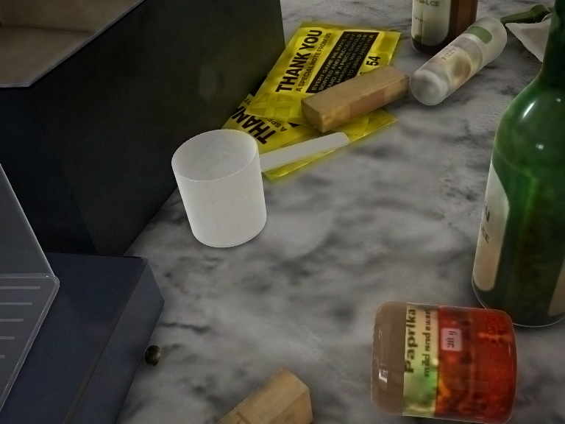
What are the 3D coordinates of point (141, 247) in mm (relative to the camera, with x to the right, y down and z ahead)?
(-81, 21, 346)

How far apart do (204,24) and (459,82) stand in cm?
17.8

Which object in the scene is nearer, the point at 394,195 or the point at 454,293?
the point at 454,293

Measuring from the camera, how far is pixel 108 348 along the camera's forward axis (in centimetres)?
25.8

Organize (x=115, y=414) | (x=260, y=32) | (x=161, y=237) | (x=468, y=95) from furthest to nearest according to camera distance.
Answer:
(x=260, y=32)
(x=468, y=95)
(x=161, y=237)
(x=115, y=414)

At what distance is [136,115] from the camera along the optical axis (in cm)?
32.7

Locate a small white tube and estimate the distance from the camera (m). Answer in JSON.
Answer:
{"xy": [474, 54], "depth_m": 0.422}

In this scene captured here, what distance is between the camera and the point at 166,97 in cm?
35.2

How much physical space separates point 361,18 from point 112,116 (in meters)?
0.309

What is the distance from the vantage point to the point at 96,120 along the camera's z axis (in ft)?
0.975

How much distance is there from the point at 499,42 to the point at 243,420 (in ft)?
1.110

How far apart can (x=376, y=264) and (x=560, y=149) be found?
4.94 inches

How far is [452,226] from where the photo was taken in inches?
13.08

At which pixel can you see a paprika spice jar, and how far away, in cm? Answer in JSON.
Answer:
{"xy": [436, 369], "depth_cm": 22.2}

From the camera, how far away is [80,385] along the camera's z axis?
242 millimetres

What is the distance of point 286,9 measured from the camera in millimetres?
573

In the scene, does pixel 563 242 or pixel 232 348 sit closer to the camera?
pixel 563 242

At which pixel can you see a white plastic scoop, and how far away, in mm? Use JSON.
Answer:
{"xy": [219, 172], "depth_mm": 355}

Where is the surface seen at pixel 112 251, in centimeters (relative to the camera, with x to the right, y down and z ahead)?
(-9.4, 2.2, 33.1)

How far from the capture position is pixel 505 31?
1.444ft
